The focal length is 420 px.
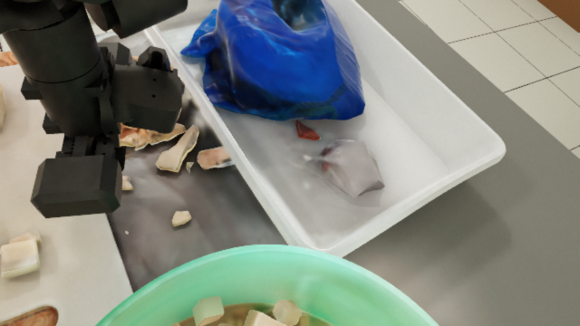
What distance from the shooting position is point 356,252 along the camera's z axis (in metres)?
0.473

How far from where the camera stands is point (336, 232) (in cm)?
47.9

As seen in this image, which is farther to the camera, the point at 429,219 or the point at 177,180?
the point at 429,219

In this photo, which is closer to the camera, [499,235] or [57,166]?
[57,166]

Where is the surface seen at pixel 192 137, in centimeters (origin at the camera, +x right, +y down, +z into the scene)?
(-12.0, -3.2, 51.2)

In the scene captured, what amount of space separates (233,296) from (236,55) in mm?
292

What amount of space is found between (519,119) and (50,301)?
68.1 centimetres

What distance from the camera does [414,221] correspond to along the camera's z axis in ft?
1.684

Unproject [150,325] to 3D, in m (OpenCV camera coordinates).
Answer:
(-0.102, 0.119, 0.305)

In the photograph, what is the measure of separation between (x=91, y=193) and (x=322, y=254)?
18.2 cm

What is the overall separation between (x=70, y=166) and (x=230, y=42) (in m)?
0.260

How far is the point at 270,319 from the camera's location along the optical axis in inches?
11.55

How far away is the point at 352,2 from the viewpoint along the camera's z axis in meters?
0.637

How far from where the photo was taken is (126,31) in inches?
12.47

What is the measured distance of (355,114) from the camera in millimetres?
595

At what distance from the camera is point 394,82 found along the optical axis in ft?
1.995
